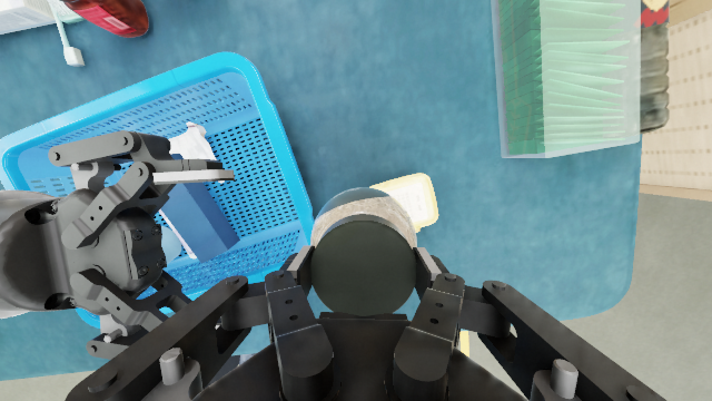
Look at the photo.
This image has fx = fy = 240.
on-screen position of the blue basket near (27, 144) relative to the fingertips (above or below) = above
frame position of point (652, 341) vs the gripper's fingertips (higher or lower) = lower
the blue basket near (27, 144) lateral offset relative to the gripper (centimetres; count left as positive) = 40.0
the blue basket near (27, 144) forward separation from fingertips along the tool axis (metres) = 0.135
